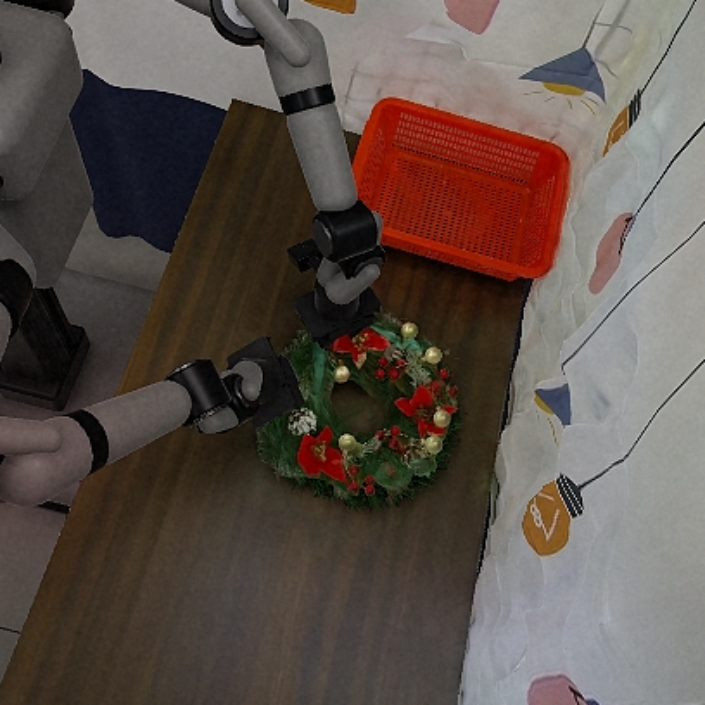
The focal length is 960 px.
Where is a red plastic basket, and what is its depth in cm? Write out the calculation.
Pixel: (546, 170)
Endpoints: (439, 260), (479, 121)
Size in the image = √((479 - 439)² + (260 - 121)²) = 145 px
Real size ≈ 24.0 cm
Distance = focal length · real size / size in the image = 960 · 24.0 / 145 = 158.9 cm
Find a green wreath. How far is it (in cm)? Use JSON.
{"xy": [398, 474], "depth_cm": 133.5}
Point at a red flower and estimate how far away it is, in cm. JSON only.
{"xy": [318, 457], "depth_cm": 131.9}
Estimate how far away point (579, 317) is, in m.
1.212
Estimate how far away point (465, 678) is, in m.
1.263
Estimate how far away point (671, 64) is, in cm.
110.1
